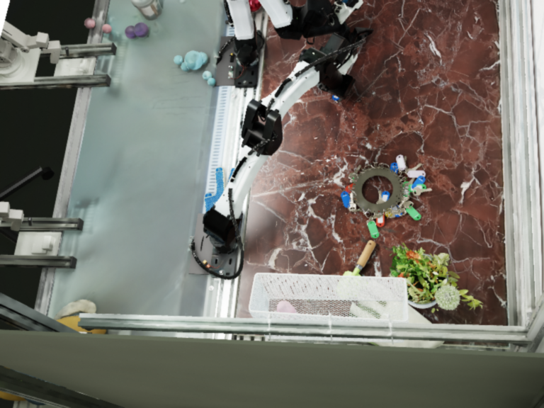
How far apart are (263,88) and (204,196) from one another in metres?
0.390

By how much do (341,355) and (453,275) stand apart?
0.855 metres

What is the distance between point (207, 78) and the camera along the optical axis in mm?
2320

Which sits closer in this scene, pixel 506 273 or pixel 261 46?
pixel 506 273

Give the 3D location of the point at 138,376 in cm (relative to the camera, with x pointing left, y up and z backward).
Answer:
(26.2, -33.8, -147.1)

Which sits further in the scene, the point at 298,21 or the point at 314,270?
the point at 298,21

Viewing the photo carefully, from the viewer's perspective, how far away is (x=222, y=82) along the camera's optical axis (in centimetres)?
232.4

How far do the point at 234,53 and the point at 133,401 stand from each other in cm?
109.9

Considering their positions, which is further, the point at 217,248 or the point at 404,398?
the point at 217,248

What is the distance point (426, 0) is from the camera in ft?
7.522

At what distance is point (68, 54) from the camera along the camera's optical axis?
2391 millimetres

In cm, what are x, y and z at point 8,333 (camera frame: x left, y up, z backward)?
(40.6, -20.0, -115.6)

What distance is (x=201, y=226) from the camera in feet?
7.058

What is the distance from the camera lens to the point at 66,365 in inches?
55.54

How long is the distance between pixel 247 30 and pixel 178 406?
1.058 m

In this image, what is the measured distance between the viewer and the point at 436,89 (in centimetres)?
217.0

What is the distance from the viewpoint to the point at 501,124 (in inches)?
82.14
